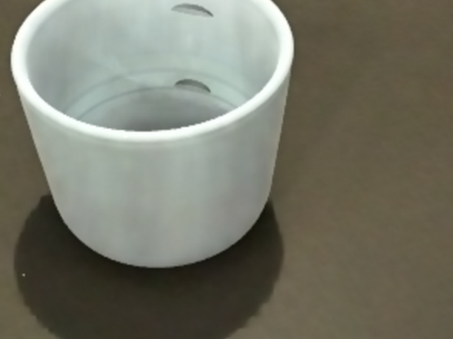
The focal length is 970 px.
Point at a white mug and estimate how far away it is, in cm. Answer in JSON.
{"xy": [124, 144], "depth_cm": 28.1}
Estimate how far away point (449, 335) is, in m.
0.31
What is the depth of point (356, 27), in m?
0.44
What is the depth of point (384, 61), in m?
0.42
